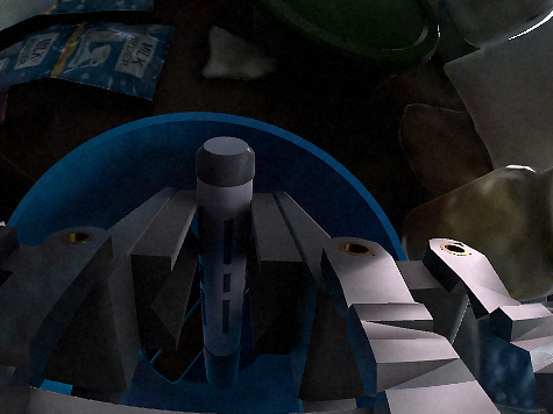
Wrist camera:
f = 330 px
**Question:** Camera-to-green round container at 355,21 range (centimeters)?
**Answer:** Approximately 25.5 centimetres.

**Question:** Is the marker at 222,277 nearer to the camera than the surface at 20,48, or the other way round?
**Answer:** The marker at 222,277.

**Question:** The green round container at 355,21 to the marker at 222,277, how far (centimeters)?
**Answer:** Approximately 25.1 centimetres.

